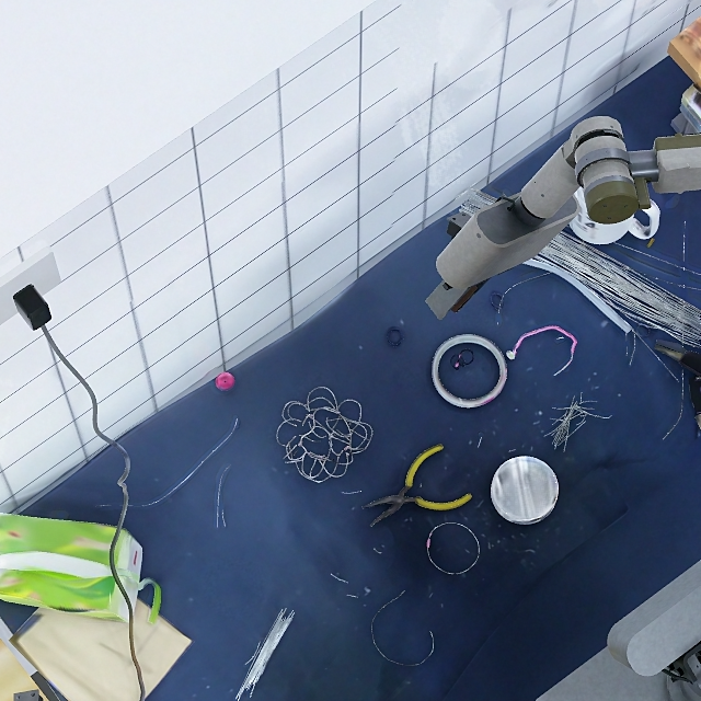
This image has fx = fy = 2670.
Q: Depth of the white ring near (445,346) from the viewer? Use a full sentence.
A: Seen from the camera, the white ring near (445,346) lies at a depth of 3.22 m.
Q: Give me the depth of the dark cable near (144,691). Use a full sentence.
A: The camera sees the dark cable near (144,691) at a depth of 3.07 m.
Q: Which is further off, the yellow handled pliers near (402,500) or point (639,198)? Use a full sentence.
A: Of the yellow handled pliers near (402,500) and point (639,198), the one farther from the camera is the yellow handled pliers near (402,500).
